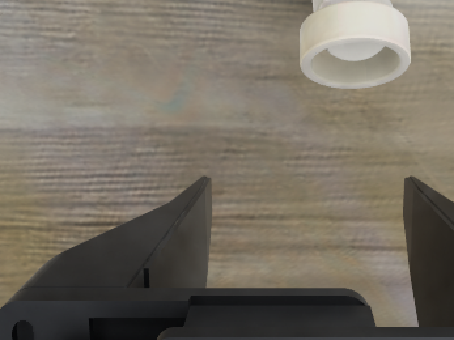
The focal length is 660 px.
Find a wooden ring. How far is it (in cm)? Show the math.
Pixel: (321, 24)
Edges: (299, 44), (409, 44)
Apparent size = 409 - 299 = 110 px
Real size: about 3.8 cm
Distance = focal length * real size / apparent size = 660 * 3.8 / 110 = 22.8 cm
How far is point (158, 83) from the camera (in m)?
0.34
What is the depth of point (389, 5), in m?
0.23
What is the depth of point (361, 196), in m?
0.37
